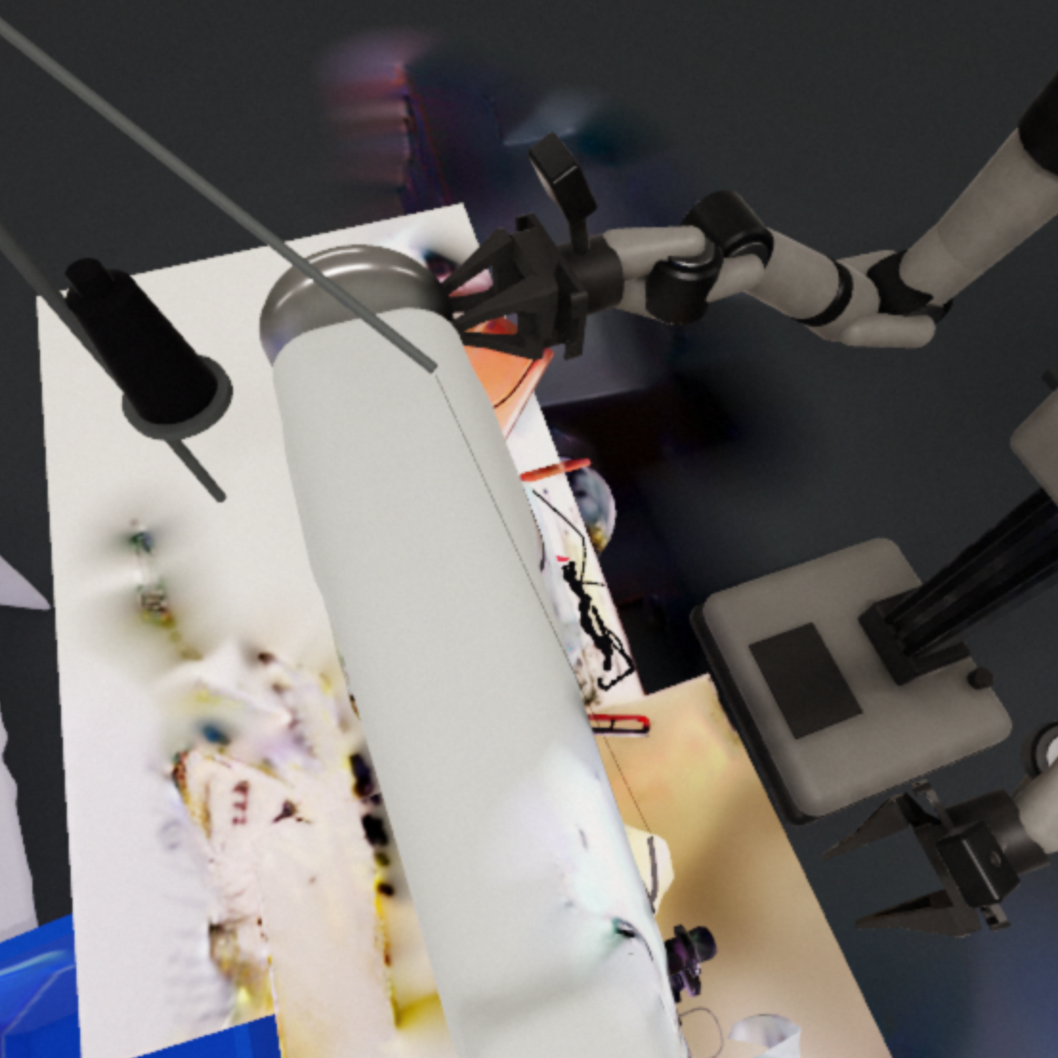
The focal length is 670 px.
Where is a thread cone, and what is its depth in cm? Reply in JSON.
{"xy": [176, 382], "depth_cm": 54.6}
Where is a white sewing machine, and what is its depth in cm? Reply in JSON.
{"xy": [447, 665], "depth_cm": 32.4}
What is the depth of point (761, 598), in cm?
142.2
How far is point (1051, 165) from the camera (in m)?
0.54
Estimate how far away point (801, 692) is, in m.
1.32
